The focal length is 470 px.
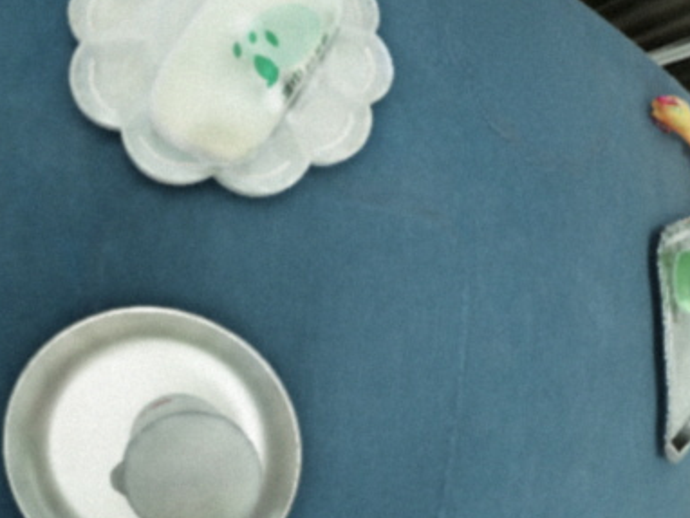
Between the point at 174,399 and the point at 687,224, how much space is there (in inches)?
19.33

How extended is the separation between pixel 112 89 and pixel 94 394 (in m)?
0.14

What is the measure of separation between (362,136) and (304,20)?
0.07 m

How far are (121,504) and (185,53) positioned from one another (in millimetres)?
204

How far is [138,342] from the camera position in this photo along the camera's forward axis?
0.627 ft

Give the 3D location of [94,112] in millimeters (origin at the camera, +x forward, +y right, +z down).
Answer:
(180, -111, -65)

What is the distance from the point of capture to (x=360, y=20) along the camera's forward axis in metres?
0.25

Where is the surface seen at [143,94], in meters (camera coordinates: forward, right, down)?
(0.193, -0.094, -0.076)

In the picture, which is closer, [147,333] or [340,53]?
[147,333]

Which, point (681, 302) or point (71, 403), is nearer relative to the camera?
point (71, 403)

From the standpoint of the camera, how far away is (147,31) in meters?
0.19

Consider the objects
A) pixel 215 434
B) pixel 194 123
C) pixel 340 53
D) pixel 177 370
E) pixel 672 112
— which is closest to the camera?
pixel 215 434

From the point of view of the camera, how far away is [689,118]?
0.38 metres

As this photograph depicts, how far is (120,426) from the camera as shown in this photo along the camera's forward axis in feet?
0.61

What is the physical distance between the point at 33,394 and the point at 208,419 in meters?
0.09

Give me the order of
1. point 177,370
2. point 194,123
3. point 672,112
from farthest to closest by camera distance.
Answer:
point 672,112 → point 177,370 → point 194,123

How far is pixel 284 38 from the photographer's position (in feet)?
0.63

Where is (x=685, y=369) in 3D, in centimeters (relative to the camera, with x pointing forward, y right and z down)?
(41.0, 37.7, 12.1)

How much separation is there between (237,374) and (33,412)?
98 millimetres

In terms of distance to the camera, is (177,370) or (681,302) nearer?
(177,370)

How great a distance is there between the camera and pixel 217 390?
0.21 meters

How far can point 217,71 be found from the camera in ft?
0.58

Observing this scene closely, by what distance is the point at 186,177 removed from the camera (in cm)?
19.7
